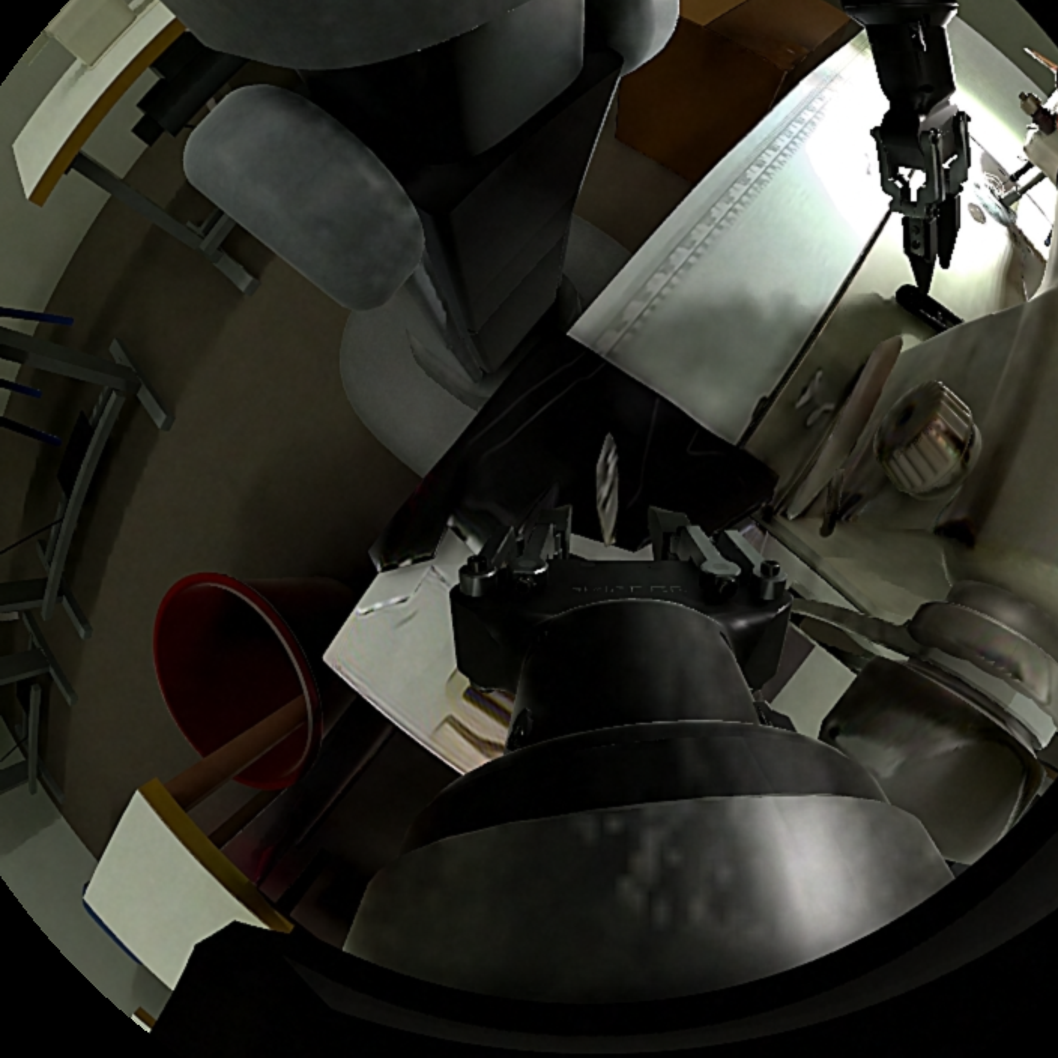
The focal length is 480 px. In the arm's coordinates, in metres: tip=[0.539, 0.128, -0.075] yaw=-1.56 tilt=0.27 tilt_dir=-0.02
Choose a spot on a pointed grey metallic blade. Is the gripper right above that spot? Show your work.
Pointed grey metallic blade: at (609, 483)
Going straight down, the gripper lands at: (607, 510)
Error right in the image ≈ 0.001 m
Error up in the image ≈ 0.014 m
Image right, in the arm's axes = (cos(yaw), sin(yaw)) = (cos(-1.56), sin(-1.56)) = (0.011, -1.000)
Image up, in the arm's axes = (-sin(yaw), cos(yaw)) = (1.000, 0.011)
Move = error right × image right + error up × image up = 0.001 × (0.011, -1.000) + 0.014 × (1.000, 0.011) = (0.014, -0.001) m
Goal = tip + move = (0.539, 0.128) + (0.014, -0.001) = (0.553, 0.127) m
Distance to move = √(0.014² + (-0.001)²) = 0.014 m
Lined up (within 0.02 m)? 0.014 < 0.02, so yes
